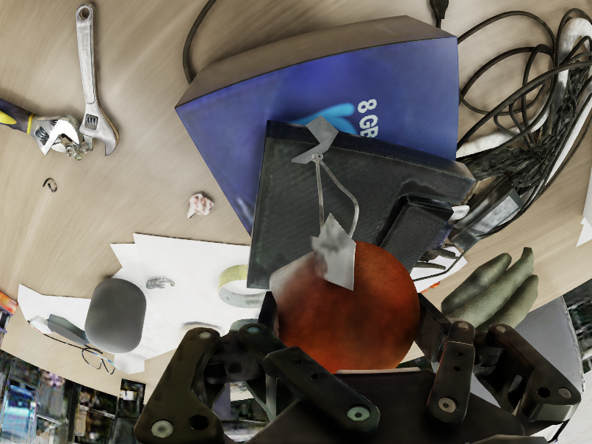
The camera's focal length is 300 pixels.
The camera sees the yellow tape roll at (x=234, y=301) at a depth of 44.5 cm.
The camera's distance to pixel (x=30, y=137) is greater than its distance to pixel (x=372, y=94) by 6.9 cm.
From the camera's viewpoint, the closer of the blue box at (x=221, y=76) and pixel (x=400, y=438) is pixel (x=400, y=438).
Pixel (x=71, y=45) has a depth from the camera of 18.0 cm.
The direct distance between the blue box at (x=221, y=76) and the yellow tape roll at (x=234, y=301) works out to 34.8 cm.
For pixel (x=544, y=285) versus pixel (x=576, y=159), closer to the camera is pixel (x=576, y=159).
